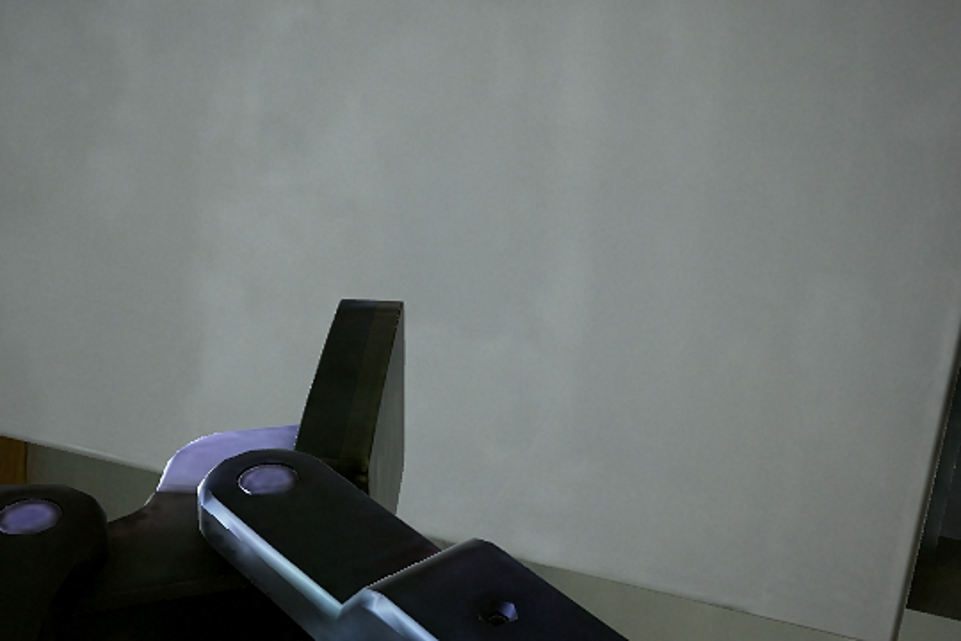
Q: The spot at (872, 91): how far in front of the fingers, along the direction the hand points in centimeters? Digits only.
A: 10.7
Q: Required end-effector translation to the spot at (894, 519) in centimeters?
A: right: 5.5, down: 9.2 and forward: 10.1
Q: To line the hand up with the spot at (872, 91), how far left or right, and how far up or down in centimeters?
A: right: 4.1 and up: 0.4
